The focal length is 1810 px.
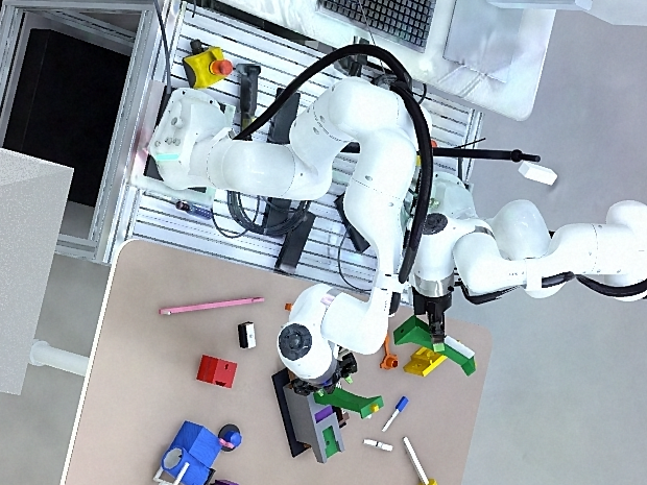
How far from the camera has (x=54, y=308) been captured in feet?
15.663

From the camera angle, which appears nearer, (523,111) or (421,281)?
(421,281)

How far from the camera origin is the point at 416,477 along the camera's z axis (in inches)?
175.65

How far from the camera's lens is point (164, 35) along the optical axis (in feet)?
12.910

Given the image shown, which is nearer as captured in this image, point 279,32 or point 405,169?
point 405,169

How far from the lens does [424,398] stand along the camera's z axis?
4.446m

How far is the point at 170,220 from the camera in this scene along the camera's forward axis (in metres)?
4.053

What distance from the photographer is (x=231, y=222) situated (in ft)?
13.677

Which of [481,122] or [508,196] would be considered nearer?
[481,122]

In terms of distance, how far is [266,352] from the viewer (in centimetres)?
408.8

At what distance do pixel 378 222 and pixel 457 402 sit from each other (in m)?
1.195

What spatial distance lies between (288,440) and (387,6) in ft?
3.435

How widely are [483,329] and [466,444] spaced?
296 millimetres

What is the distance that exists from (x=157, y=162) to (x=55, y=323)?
0.968m

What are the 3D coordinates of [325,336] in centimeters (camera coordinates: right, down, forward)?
(0.3, 18.1, 349.3)

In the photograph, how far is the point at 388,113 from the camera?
3.480 meters

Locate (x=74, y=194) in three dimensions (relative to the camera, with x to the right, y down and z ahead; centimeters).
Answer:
(-61.7, -11.9, 449.9)
